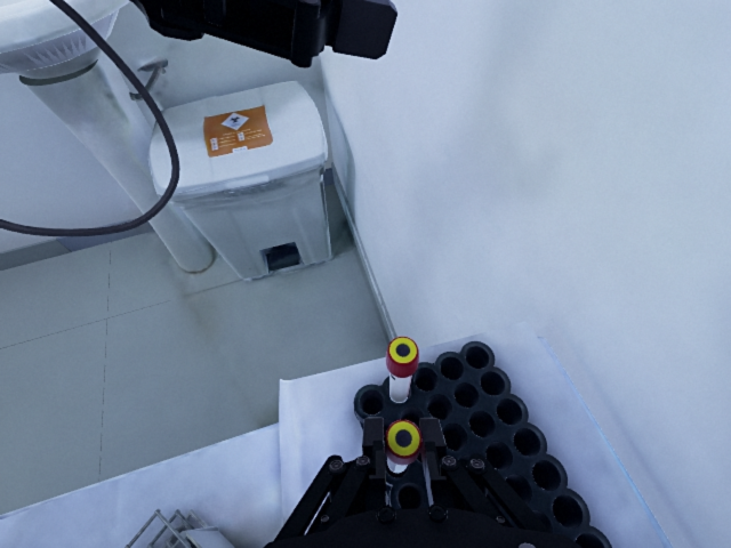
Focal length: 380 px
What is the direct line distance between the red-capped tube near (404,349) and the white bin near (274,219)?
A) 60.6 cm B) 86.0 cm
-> B)
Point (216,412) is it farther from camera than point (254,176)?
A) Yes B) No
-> A)
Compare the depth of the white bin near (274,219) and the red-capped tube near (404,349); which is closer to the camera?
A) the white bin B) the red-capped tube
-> B)
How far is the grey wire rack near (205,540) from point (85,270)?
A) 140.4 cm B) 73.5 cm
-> A)
